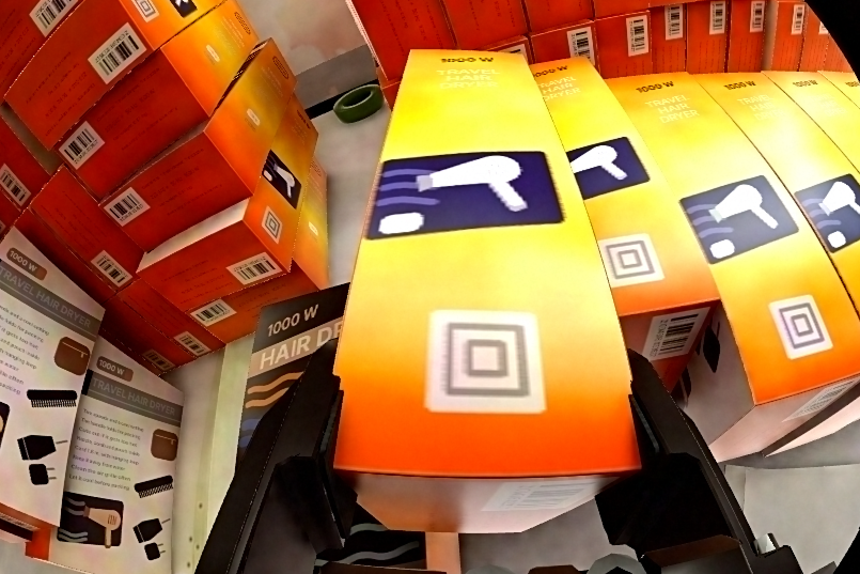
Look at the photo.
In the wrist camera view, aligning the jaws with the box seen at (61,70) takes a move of 23 cm to the left and 11 cm up.
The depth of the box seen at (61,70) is 14 cm.
